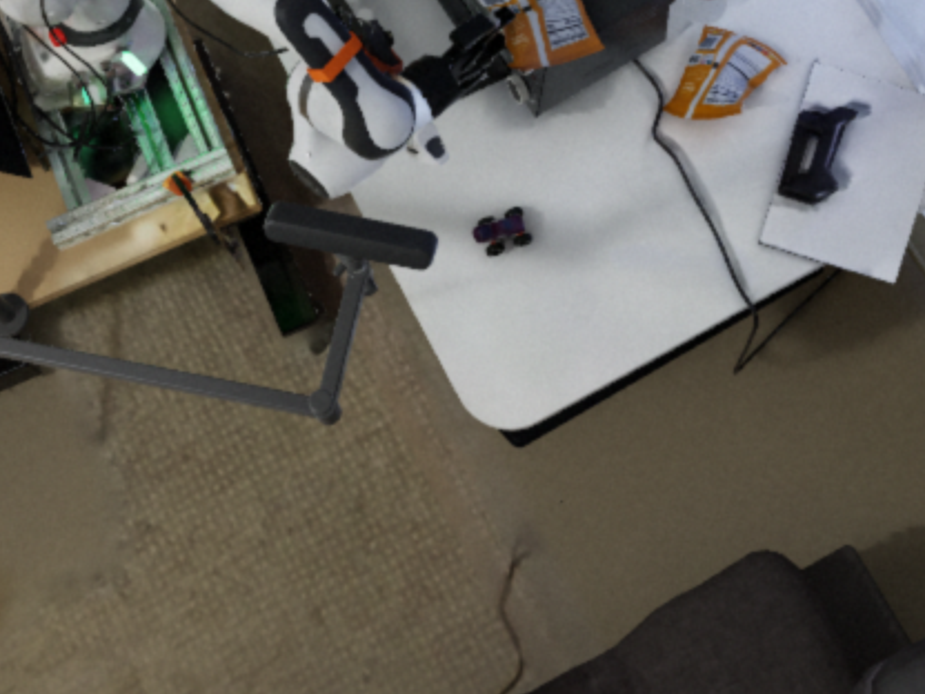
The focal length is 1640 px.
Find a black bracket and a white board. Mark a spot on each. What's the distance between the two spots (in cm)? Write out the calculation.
Black bracket: pixel (814, 127), depth ≈ 234.0 cm
White board: pixel (886, 134), depth ≈ 234.9 cm
Difference in the image plane ≈ 10.4 cm
Depth difference = 234.9 − 234.0 = 0.9 cm
Straight-line distance = √(difference in the image plane² + depth difference²) = √(10.4² + 0.9²) = 10.4 cm
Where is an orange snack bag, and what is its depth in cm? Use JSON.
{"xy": [557, 12], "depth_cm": 218.3}
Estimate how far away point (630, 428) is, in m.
2.97
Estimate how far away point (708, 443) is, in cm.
295.6
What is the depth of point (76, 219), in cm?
232.5
